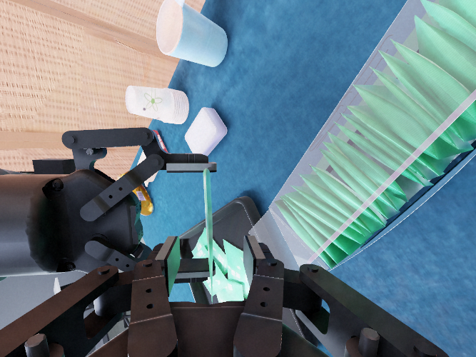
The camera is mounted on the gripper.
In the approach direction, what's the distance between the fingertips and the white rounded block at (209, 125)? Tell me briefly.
12.4 inches more.
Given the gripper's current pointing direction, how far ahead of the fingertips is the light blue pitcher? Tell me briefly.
10.5 inches more.
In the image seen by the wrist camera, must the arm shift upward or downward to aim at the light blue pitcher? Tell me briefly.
The answer is up.
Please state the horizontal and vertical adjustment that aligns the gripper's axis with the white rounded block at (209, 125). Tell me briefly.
0.3 inches left and 4.3 inches up should do it.
